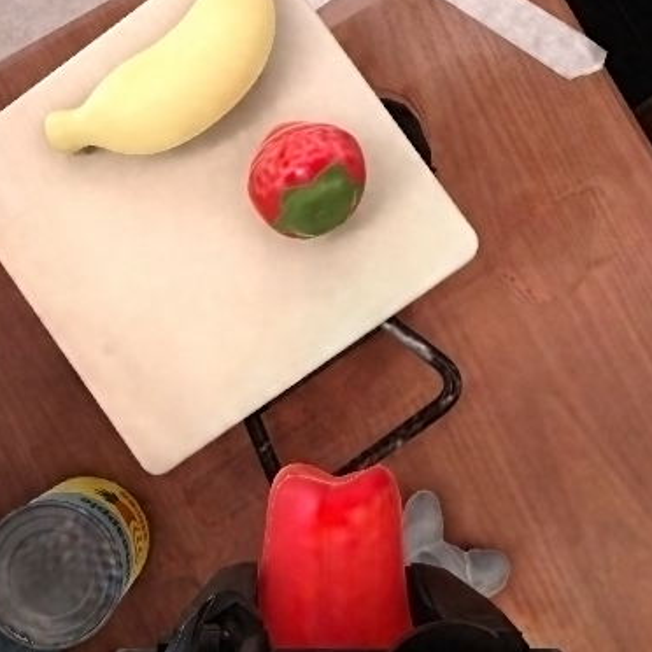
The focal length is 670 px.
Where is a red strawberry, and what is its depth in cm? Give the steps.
Position in the image: (298, 186)
Edge pixels: (301, 239), (312, 122)
Apparent size = √((312 - 301)² + (239 - 122)²) = 118 px
Physical size ≈ 3.9 cm
Distance = focal length · physical size / apparent size = 670 · 3.9 / 118 = 22.1 cm
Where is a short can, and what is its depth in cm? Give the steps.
Position in the image: (93, 524)
Edge pixels: (14, 510), (113, 609)
Apparent size = √((113 - 14)² + (609 - 510)²) = 140 px
Physical size ≈ 6.2 cm
Distance = focal length · physical size / apparent size = 670 · 6.2 / 140 = 29.7 cm
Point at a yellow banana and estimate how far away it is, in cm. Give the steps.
Position in the image: (225, 39)
Edge pixels: (147, 49), (211, 124)
Apparent size = √((211 - 147)² + (124 - 49)²) = 99 px
Physical size ≈ 3.2 cm
Distance = focal length · physical size / apparent size = 670 · 3.2 / 99 = 21.7 cm
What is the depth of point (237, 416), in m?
0.245
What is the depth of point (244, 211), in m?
0.249
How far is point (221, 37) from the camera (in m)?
0.221
